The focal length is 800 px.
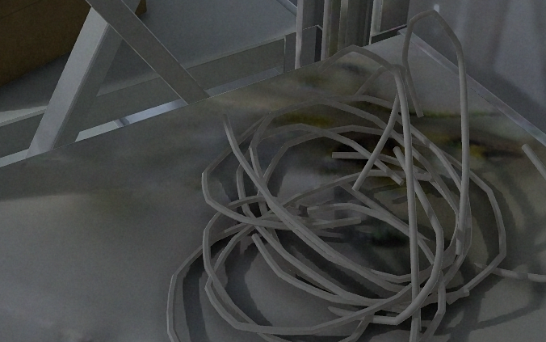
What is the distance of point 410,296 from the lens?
1.233 feet

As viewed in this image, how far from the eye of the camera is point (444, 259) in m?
0.389

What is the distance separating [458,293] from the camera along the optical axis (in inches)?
15.17

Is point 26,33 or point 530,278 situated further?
point 26,33

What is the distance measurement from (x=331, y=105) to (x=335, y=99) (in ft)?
0.096

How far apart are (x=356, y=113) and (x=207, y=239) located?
11.9 centimetres

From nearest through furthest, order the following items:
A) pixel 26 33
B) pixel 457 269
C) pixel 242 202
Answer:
1. pixel 457 269
2. pixel 242 202
3. pixel 26 33

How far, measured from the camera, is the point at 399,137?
451 millimetres

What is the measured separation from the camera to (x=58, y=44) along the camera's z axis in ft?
2.075

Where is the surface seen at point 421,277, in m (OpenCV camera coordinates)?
(0.071, 0.051, 0.380)

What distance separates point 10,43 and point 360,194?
11.89 inches

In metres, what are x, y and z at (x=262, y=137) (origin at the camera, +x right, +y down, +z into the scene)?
(-0.006, -0.019, 0.462)

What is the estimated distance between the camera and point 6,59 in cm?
60.0

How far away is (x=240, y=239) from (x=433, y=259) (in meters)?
0.098

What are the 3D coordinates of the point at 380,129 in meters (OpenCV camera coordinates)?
(0.066, -0.025, 0.483)

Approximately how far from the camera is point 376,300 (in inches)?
14.72

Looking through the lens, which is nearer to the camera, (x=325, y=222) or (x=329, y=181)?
(x=325, y=222)

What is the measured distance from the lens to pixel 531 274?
39.3 cm

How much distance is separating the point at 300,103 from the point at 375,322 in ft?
0.541

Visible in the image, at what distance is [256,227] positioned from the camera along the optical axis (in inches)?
16.19

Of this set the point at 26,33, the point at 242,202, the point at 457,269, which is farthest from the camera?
the point at 26,33

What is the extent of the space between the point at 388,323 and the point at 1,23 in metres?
0.368
